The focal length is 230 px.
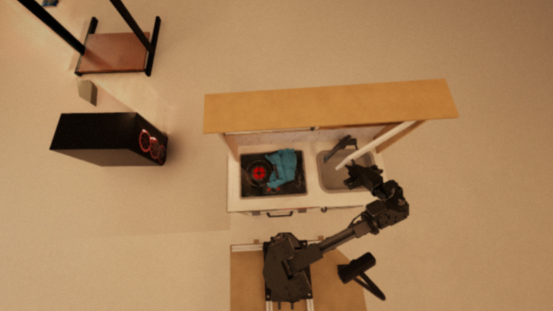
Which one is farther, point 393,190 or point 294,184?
point 294,184

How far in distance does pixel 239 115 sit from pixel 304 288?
40.2 centimetres

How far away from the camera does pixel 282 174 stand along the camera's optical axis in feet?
3.096

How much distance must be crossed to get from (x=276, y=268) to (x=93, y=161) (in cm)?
147.3

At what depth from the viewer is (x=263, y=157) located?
1000 millimetres

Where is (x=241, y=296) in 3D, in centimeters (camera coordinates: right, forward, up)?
(-12.4, 83.1, -48.2)

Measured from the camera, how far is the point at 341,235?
48.8 cm

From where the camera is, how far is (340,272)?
1.771 feet

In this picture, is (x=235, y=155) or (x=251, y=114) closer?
(x=251, y=114)

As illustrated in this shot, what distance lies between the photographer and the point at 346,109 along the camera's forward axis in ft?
1.944

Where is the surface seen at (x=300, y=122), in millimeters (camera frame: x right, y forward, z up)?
(60, 582, 86)

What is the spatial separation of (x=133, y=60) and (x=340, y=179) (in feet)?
5.807

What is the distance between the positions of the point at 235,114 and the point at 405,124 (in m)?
0.433

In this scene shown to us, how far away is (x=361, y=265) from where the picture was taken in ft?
1.766

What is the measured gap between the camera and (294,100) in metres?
0.599

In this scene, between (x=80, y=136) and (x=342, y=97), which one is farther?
(x=80, y=136)

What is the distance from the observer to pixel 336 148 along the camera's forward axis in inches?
33.49

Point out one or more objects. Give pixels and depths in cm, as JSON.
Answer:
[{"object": "blue fabric", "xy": [287, 165], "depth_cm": 95.7}, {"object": "cupboard door", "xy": [353, 155], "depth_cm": 57.2}]
